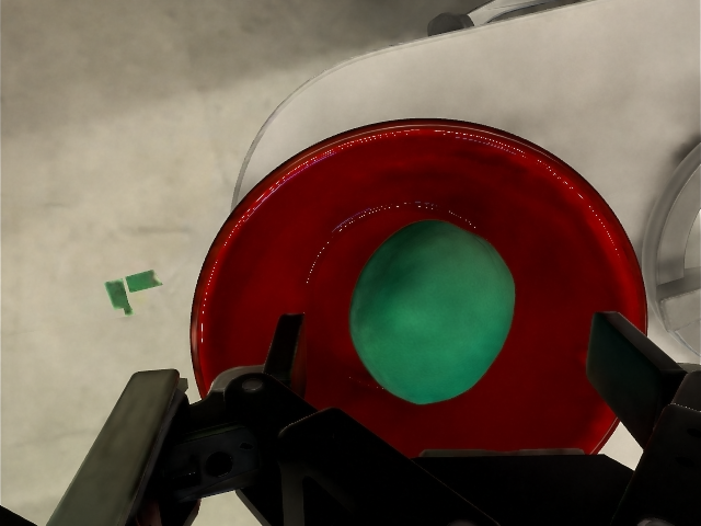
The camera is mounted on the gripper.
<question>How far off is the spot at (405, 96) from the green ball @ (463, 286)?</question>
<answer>Around 0.105m.</answer>
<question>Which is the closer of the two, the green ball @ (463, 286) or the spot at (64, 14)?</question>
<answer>The green ball @ (463, 286).</answer>
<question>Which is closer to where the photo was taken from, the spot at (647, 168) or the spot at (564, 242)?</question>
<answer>The spot at (564, 242).</answer>
